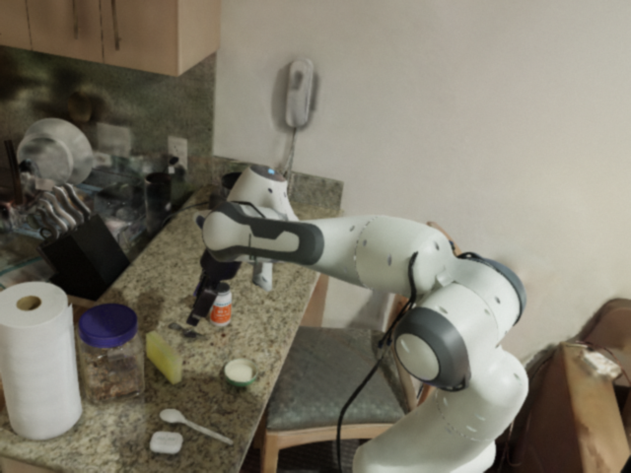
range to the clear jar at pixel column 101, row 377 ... 4.2 feet
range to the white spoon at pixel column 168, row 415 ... 4.3 feet
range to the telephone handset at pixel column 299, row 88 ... 6.3 feet
